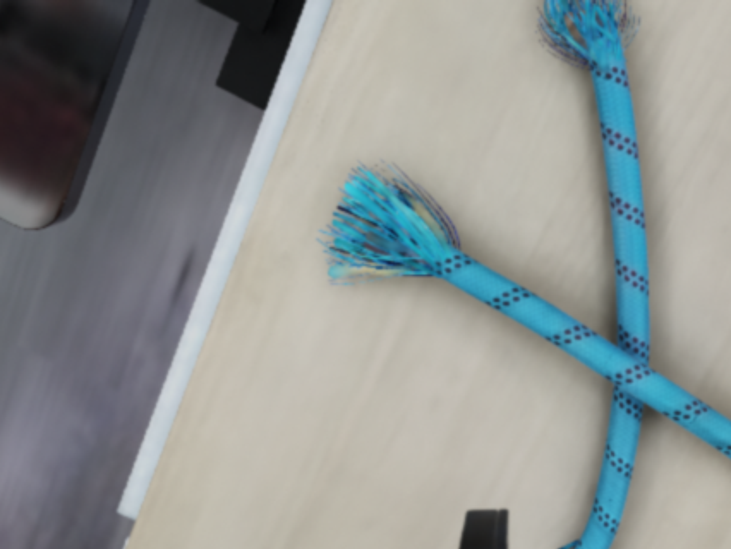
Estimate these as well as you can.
[INFO] fingertip aim correction toward the blue rope @ 419,244: Left 0.07 m, then up 0.02 m
[INFO] the spot at pixel 493,26 left/right of gripper: Left
[INFO] Cam view up-or-down from the tool axis for the spot at pixel 493,26: Up
